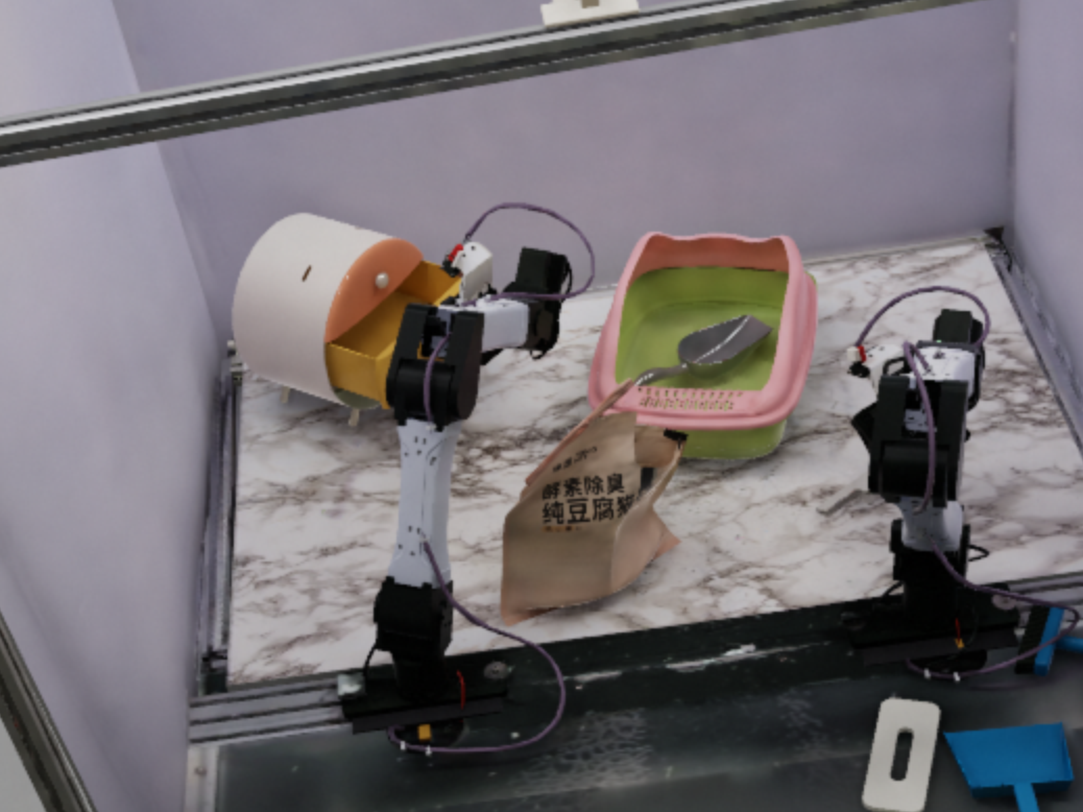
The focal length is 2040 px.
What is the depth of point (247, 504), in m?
2.780
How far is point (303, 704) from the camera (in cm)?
247.7
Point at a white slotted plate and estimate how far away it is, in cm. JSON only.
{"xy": [881, 792], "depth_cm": 223.7}
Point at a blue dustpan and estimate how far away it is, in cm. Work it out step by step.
Position in the image: (1025, 748)
Endpoints: (970, 793), (1070, 784)
Size in pixels = √((1070 − 970)² + (793 − 784)²) = 100 px
Actual size ≈ 10.6 cm
Distance from the camera = focal length × actual size ÷ size in pixels = 2040 × 10.6 ÷ 100 = 216.2 cm
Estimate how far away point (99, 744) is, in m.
2.108
